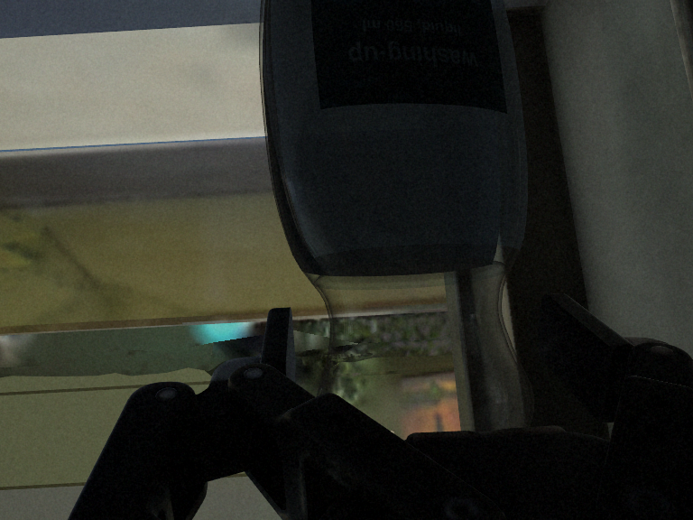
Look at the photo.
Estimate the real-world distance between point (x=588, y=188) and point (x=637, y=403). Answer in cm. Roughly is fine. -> 15
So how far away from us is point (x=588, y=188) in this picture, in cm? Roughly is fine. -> 22
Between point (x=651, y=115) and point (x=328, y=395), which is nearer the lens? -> point (x=328, y=395)
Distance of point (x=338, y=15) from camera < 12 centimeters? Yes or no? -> no
